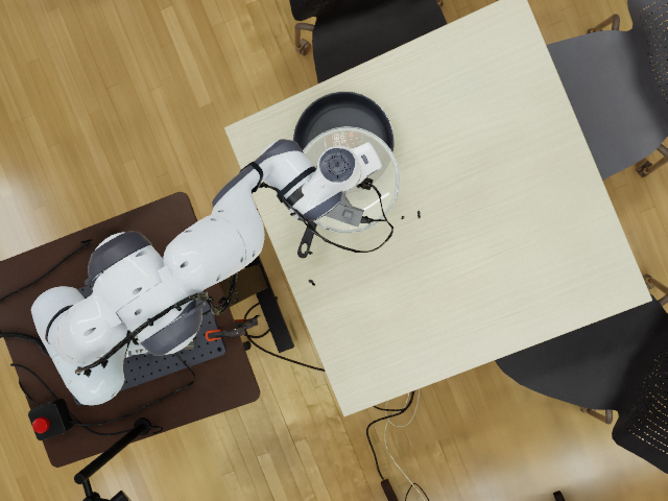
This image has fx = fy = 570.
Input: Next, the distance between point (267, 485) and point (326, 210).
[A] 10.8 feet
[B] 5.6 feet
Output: B
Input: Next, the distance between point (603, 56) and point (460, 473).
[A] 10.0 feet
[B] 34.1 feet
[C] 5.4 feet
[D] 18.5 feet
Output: C
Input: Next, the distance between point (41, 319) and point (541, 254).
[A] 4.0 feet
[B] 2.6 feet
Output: A
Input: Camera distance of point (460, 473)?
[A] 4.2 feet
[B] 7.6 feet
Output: B
